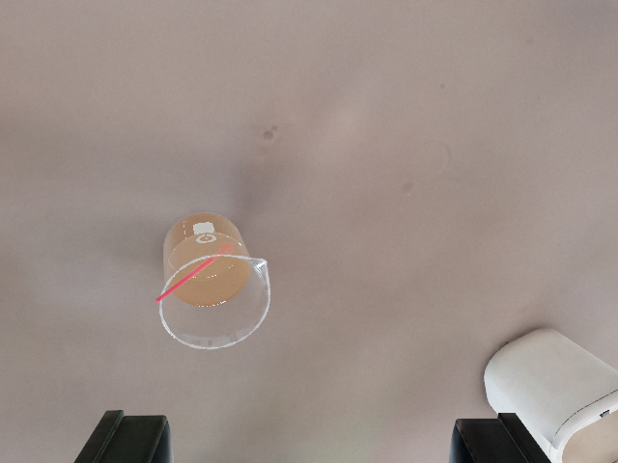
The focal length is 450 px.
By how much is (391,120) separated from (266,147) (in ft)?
0.389

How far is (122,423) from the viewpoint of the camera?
10.1cm

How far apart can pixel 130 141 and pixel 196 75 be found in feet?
0.238

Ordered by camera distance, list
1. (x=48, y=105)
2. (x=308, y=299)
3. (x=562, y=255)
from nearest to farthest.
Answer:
(x=48, y=105), (x=308, y=299), (x=562, y=255)

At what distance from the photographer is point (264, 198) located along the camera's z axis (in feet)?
1.309

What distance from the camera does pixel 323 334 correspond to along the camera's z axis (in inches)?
18.92

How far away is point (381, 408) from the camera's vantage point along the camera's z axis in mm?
556

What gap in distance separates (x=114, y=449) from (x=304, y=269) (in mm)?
350

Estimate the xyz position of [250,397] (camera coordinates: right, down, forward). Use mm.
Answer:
(-64, 182, 485)

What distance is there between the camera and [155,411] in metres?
0.453

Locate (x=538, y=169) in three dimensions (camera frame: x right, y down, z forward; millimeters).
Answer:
(245, -67, 482)

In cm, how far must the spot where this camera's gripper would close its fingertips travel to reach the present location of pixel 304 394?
41.1

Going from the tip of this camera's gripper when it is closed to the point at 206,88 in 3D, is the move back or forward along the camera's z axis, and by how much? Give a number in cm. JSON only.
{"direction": "forward", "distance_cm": 22.9}

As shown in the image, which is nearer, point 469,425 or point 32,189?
point 469,425

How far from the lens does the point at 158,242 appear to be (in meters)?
0.385

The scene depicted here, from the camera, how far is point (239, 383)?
0.472 meters

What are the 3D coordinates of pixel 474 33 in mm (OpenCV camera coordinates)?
(147, -176, 399)

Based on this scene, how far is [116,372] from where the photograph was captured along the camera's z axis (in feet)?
1.384

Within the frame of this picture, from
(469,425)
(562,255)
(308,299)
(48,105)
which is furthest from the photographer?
(562,255)

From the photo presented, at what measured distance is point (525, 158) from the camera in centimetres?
47.2

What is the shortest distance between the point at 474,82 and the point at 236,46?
223 millimetres

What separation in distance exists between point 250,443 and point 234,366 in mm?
116

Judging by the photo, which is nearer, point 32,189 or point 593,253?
point 32,189

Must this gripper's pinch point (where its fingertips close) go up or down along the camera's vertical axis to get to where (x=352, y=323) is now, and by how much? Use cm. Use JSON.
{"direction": "down", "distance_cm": 5.0}

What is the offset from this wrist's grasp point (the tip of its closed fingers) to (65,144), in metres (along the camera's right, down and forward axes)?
(-0.184, -0.116, 0.214)

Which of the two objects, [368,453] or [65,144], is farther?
[368,453]

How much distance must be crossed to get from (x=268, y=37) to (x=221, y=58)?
4.1 centimetres
